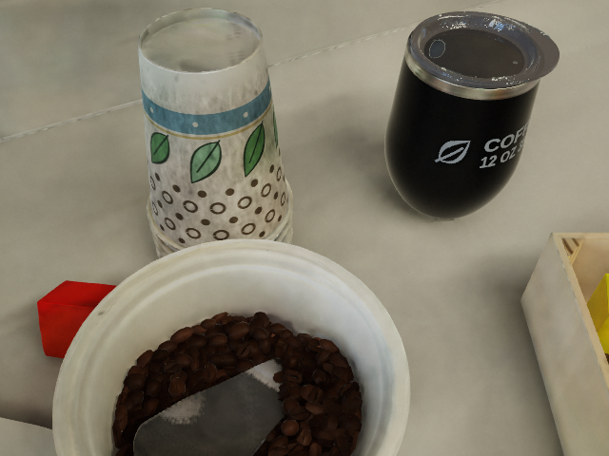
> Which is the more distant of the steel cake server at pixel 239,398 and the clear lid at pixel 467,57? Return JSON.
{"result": "clear lid"}
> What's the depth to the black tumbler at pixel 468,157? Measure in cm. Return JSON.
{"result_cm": 35.0}
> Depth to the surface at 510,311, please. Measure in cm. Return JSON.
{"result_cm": 36.1}
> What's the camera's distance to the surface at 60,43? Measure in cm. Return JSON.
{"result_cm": 43.5}
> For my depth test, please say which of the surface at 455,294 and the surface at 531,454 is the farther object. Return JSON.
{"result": "surface at 455,294"}
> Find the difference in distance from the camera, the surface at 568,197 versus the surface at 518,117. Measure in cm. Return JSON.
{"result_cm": 8.9}
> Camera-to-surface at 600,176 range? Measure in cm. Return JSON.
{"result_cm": 44.3}
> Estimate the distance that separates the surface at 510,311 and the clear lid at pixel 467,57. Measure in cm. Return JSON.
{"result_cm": 15.3}
